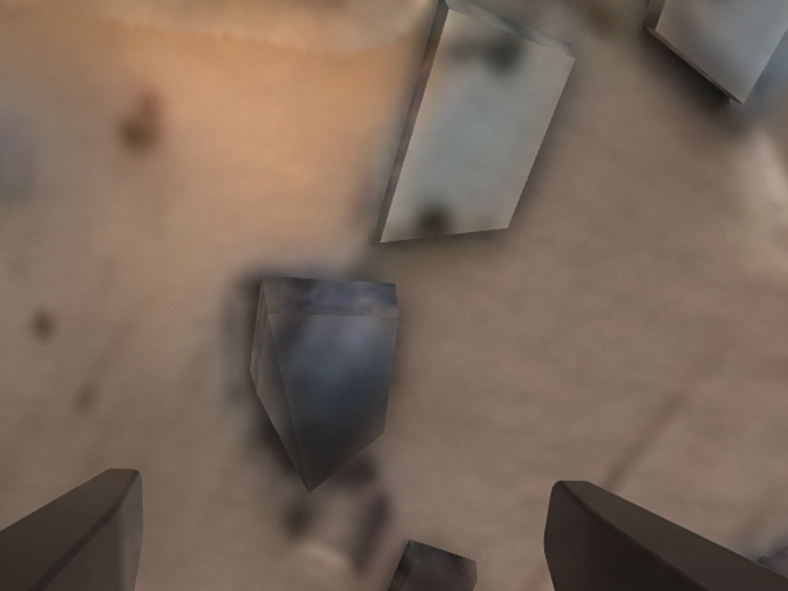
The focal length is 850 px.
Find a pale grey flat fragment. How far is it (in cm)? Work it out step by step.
Position in the image: (465, 95)
Endpoints: (450, 234), (509, 19)
Span in the image = sqrt((509 - 450)^2 + (234 - 19)^2) = 223 px
Real span ≈ 3.8 cm
Distance from the camera = focal length * real span / span in the image = 850 * 3.8 / 223 = 14.5 cm
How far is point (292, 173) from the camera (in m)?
0.16
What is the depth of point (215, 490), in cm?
17.7
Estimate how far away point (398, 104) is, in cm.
15.5
